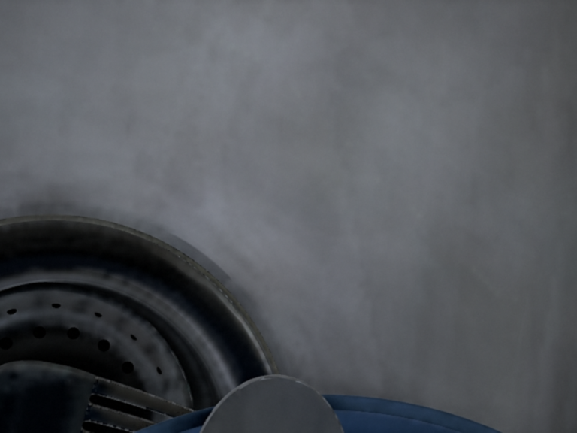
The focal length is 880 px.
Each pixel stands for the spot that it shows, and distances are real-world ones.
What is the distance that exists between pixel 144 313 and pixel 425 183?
0.086m

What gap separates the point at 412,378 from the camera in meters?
0.222

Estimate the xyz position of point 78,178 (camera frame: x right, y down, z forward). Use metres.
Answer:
(-0.051, -0.009, 0.214)

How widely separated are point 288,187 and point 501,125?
2.34 inches

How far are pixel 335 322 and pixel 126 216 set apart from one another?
58mm

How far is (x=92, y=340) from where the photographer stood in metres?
0.246

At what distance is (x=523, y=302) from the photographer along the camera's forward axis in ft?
0.746

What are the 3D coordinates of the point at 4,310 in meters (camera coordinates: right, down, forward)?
(-0.076, 0.025, 0.236)

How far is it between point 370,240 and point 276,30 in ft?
0.192

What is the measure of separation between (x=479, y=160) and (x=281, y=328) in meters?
0.068

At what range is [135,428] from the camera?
0.723 ft

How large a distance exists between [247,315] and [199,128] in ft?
0.159

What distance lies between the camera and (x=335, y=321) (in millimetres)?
221

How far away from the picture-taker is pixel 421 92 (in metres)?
0.229

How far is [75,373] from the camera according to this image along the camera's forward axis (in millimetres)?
220

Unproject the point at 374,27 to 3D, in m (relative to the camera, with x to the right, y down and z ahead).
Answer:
(0.022, -0.049, 0.229)

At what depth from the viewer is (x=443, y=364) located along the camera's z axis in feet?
0.732

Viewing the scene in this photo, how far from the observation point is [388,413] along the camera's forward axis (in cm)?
15.3
